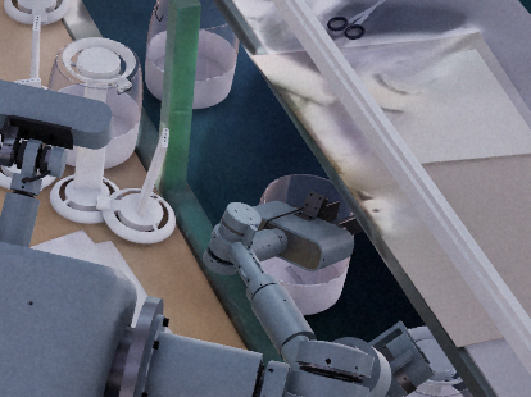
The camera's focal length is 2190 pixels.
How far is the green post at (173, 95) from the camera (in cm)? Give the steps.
Physical size ~ 5.1 cm
Edges: (161, 94), (193, 97)
Apparent size = sqrt((193 - 161)**2 + (97 - 94)**2) = 32 px
Distance from the camera = focal length * physical size / apparent size = 2190 * 5.1 / 32 = 349.0 cm
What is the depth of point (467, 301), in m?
2.763
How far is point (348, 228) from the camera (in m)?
3.224
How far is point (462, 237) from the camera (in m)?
2.505
